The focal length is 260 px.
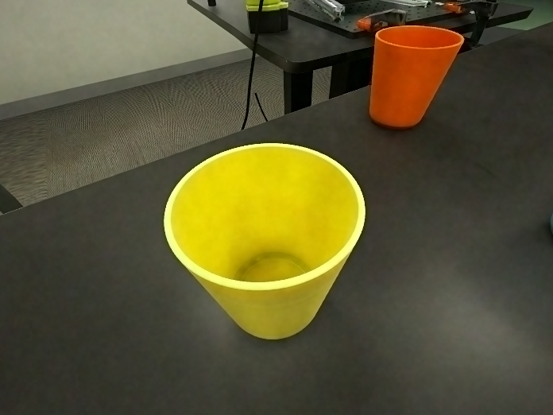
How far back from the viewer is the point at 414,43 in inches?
10.96

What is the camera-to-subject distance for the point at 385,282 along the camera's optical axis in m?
0.168

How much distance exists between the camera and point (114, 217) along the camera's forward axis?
0.711 ft

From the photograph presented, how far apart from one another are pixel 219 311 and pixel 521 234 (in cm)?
21.6

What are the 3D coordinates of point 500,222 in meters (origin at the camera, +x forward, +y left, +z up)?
(0.198, -0.168, -0.011)

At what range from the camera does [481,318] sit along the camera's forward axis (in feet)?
0.496

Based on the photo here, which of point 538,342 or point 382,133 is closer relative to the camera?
point 538,342

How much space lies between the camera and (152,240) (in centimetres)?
19.9

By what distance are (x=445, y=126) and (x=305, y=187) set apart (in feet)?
0.808

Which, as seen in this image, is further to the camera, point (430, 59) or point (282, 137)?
point (282, 137)

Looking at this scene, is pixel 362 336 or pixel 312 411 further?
pixel 362 336

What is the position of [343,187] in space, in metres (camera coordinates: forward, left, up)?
(0.115, -0.029, 0.009)

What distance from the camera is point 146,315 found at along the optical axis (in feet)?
0.525

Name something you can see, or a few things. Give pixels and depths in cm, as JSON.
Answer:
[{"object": "orange plastic cup", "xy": [426, 58], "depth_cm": 22.6}]

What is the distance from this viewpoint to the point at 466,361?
137mm

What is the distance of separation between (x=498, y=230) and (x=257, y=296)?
20.1cm

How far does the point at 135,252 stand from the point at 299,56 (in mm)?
386

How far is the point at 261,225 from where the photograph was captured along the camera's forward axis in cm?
16.2
